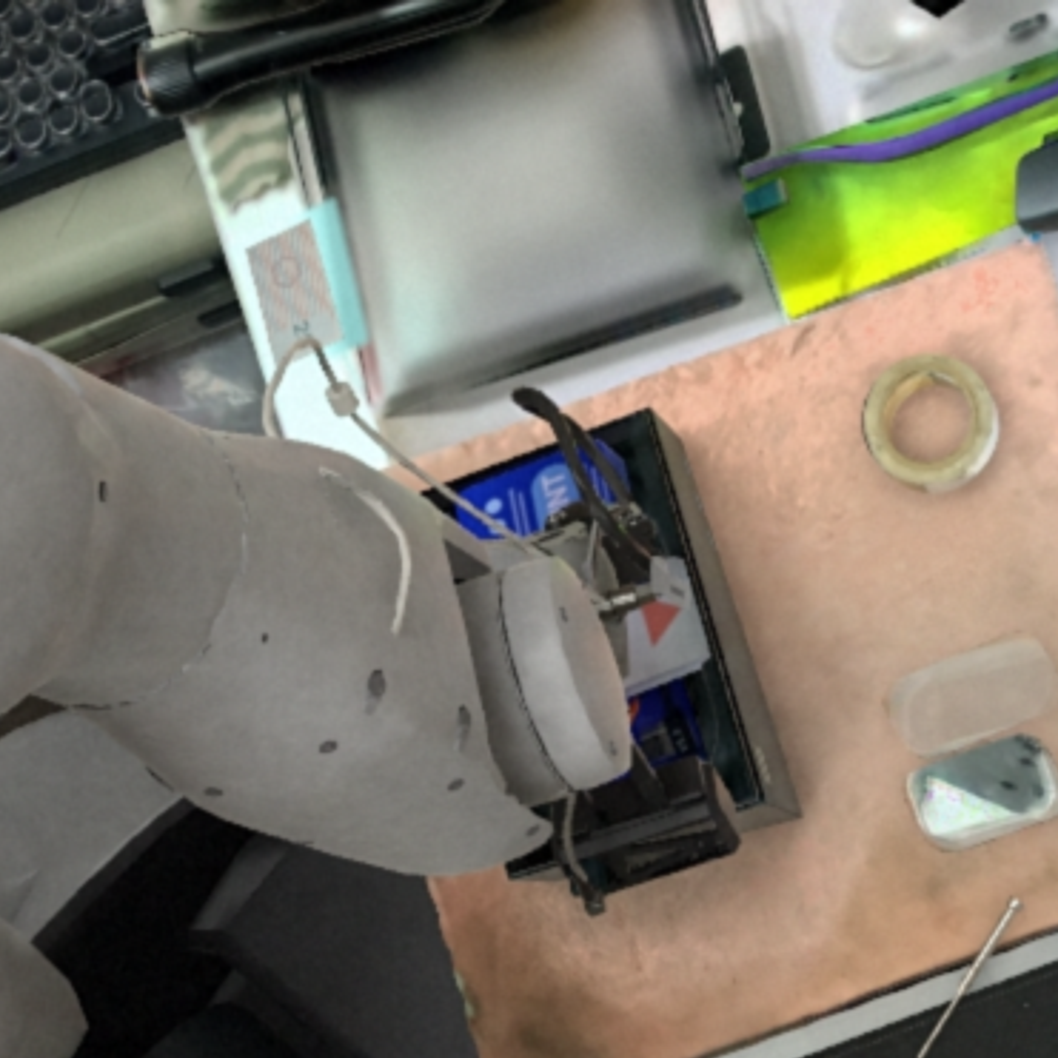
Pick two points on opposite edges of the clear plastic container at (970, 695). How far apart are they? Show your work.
True size ≈ 7.3 cm
Opposite edges: (894, 727), (1051, 662)
Apparent size = √((1051 - 894)² + (727 - 662)²) = 170 px
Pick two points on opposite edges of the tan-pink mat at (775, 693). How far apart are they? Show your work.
True size ≈ 29.4 cm
Opposite edges: (659, 371), (884, 995)
Apparent size = √((884 - 659)² + (995 - 371)²) = 663 px
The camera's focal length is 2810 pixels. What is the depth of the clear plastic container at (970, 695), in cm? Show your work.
Distance from the camera = focal length × true size / apparent size = 2810 × 7.3 / 170 = 120.7 cm
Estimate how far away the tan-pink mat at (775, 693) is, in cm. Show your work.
Distance from the camera = focal length × true size / apparent size = 2810 × 29.4 / 663 = 124.6 cm
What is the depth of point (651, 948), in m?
1.220
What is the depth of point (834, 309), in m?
1.247
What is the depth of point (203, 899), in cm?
179.4
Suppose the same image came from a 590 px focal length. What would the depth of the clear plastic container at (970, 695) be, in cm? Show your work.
Distance from the camera = focal length × true size / apparent size = 590 × 7.3 / 170 = 25.3 cm
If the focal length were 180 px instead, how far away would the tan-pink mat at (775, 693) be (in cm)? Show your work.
Distance from the camera = focal length × true size / apparent size = 180 × 29.4 / 663 = 8.0 cm
